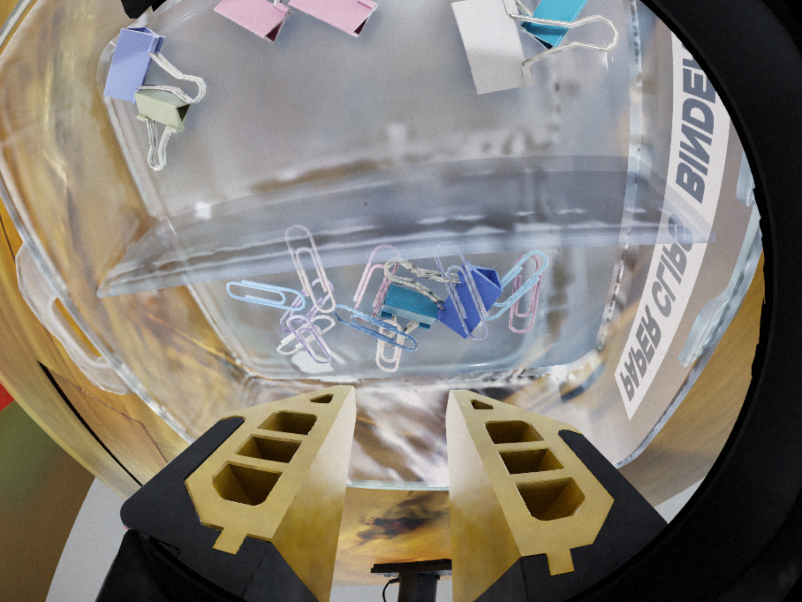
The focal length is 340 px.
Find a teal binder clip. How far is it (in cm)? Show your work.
Location: (415, 312)
Edges: (383, 302), (434, 320)
Span in the image = sqrt((434 - 383)**2 + (320 - 302)**2) = 54 px
Physical span ~ 1.6 cm
Depth = focal length * physical span / span in the image = 340 * 1.6 / 54 = 10.1 cm
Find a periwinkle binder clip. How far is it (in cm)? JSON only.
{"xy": [133, 48], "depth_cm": 5.2}
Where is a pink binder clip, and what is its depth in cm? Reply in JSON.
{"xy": [254, 19], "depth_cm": 5.1}
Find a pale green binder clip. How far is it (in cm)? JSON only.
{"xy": [147, 101], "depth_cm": 6.1}
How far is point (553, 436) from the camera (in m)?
0.063
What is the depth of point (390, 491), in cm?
20.9
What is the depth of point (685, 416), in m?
0.131
